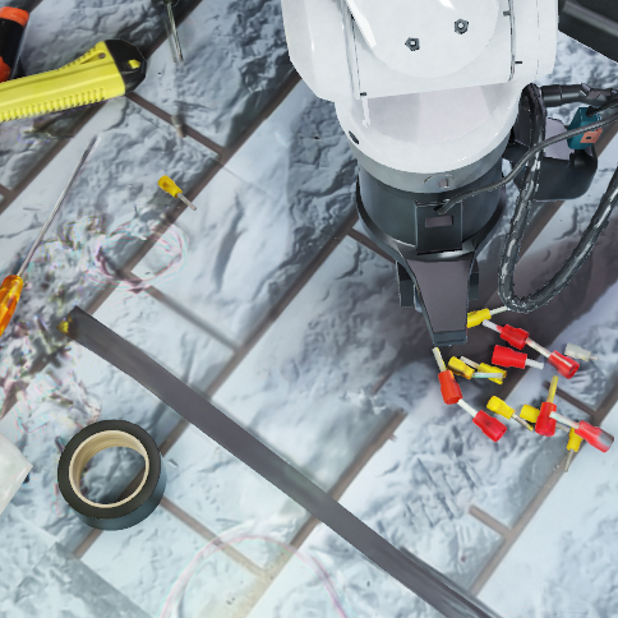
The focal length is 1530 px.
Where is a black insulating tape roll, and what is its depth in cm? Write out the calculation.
Pixel: (137, 508)
Edges: (82, 429), (142, 520)
Apparent size = √((142 - 82)² + (520 - 429)²) = 109 px
Actual size ≈ 6.0 cm
Depth = focal length · actual size / apparent size = 1530 · 6.0 / 109 = 84.2 cm
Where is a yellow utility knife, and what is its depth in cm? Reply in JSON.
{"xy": [118, 56], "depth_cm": 97.3}
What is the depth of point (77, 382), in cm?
87.6
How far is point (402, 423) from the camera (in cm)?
84.2
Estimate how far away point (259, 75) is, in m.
0.969
